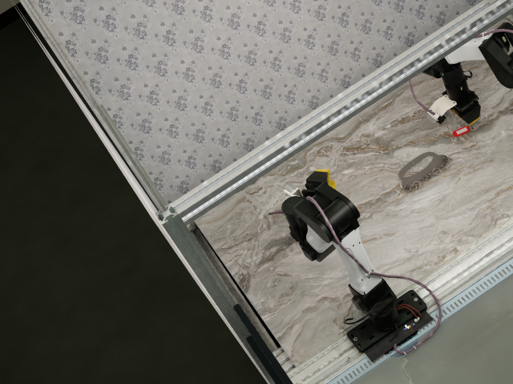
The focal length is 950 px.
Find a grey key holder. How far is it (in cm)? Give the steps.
Position in the image: (416, 179)
Opposite edges: (401, 184), (443, 155)
Size in the image = √((443 − 401)² + (184 − 155)²) = 51 px
Actual size ≈ 14.0 cm
Distance = focal length × actual size / size in the image = 950 × 14.0 / 51 = 260.8 cm
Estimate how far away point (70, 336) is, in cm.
370.3
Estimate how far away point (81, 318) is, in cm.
373.7
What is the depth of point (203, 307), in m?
3.569
